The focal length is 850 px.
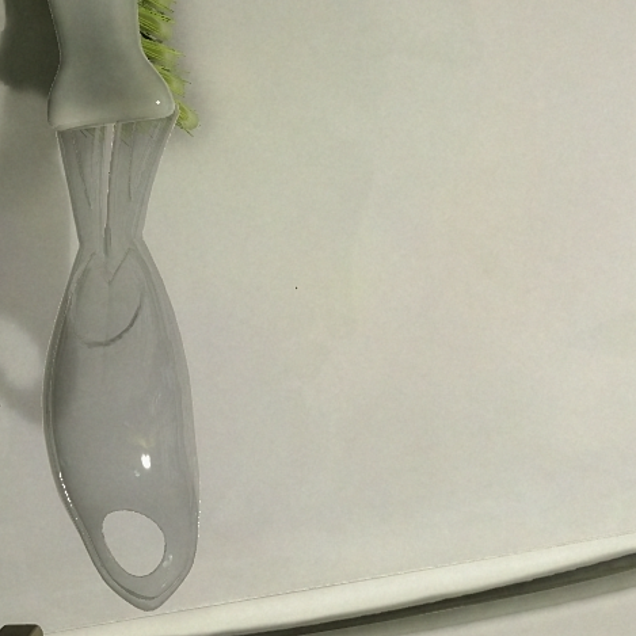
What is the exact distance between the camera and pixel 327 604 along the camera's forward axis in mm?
349

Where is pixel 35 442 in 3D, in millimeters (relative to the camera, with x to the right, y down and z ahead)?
(-104, 46, 317)

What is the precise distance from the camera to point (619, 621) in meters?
0.340

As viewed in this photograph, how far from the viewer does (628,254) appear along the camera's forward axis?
298 millimetres

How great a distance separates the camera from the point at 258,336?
308 millimetres

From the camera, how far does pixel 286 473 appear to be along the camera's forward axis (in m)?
0.314

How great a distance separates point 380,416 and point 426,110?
11.0cm

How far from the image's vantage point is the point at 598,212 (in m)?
0.296

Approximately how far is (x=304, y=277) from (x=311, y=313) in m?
0.013

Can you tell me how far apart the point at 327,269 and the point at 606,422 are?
0.377 feet

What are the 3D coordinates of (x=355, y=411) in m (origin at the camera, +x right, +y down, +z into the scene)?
(0.014, 0.034, 0.310)

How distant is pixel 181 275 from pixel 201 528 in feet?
0.309

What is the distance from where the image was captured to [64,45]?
9.69 inches

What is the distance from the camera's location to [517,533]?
0.315 meters

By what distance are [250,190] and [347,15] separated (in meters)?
0.069

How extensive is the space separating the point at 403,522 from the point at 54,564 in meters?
0.132

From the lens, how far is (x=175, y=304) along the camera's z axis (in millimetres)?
308

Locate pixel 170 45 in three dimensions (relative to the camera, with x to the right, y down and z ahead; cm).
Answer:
(-5.1, -9.5, 29.5)
